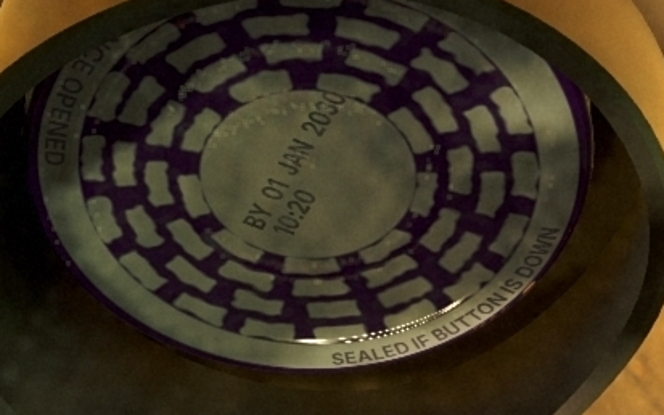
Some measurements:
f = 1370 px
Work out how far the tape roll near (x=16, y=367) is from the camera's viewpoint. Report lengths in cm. About 16 cm from the camera.
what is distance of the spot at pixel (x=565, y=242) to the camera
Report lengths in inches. Around 6 in.
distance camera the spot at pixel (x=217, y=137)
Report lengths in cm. Roughly 15 cm from the viewpoint.
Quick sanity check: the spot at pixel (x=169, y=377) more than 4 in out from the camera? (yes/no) yes
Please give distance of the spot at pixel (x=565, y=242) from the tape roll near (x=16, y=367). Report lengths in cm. roughly 7 cm
